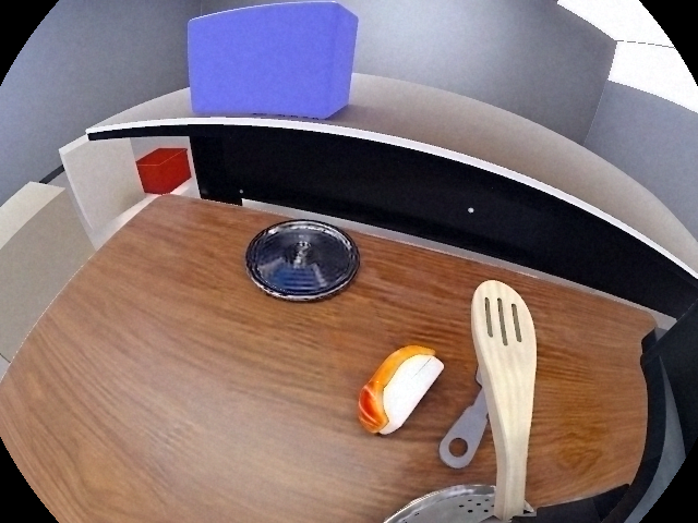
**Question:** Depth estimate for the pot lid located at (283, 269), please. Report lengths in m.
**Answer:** Estimated at 0.211 m.

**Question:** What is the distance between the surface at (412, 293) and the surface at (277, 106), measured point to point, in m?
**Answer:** About 0.207 m.

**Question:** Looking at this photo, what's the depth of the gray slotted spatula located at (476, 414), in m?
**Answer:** Depth: 0.137 m.

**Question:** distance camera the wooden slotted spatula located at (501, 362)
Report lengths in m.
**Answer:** Approximately 0.082 m.

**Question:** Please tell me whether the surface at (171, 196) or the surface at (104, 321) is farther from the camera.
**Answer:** I'd go with the surface at (171, 196).

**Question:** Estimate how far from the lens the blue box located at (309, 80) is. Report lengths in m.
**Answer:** It's roughly 0.194 m from the lens.

